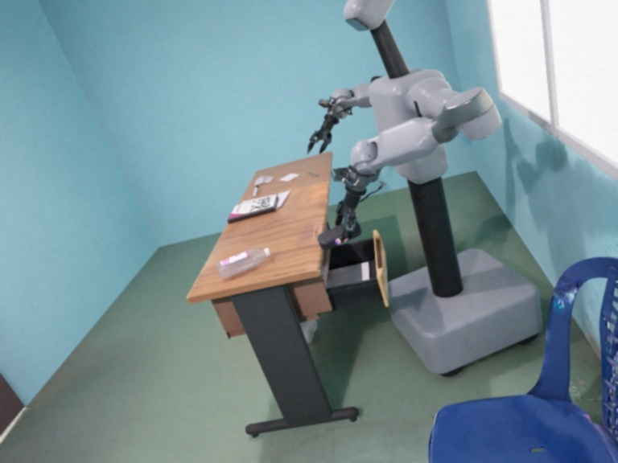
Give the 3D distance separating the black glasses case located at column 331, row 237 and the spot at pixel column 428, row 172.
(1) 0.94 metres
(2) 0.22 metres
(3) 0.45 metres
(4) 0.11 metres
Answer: 3
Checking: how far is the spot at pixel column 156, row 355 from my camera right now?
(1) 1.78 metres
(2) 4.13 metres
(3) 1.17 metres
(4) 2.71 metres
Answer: 4
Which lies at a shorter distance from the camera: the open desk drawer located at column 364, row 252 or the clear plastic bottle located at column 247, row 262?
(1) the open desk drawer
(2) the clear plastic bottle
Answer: 2
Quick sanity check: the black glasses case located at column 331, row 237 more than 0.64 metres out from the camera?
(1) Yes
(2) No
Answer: 1
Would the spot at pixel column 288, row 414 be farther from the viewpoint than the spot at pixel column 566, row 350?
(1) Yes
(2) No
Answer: 1
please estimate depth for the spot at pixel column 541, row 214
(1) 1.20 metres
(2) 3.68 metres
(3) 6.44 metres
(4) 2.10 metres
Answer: 4
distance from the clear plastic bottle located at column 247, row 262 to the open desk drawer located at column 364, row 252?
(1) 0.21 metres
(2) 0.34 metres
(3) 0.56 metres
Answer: 3
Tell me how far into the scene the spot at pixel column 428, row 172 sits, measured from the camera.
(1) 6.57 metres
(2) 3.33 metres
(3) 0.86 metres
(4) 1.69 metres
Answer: 4
